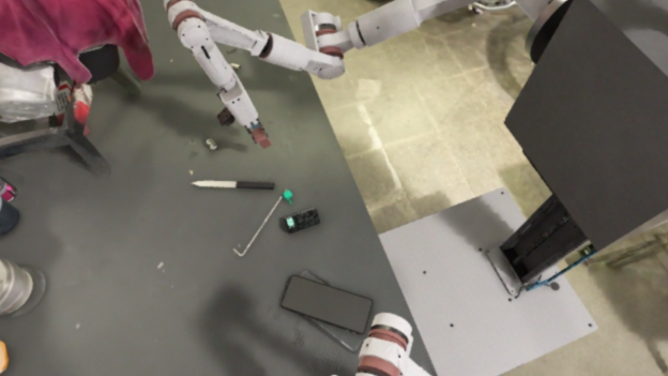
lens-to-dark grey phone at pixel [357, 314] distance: 848 millimetres.
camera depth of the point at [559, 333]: 1347 millimetres.
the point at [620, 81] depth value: 522 millimetres.
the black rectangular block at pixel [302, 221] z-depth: 926 millimetres.
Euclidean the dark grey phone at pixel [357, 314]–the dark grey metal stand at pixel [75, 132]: 714 millimetres.
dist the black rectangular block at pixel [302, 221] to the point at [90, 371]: 501 millimetres.
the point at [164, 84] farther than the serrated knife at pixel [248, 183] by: 160 millimetres.
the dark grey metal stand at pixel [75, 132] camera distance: 910 millimetres.
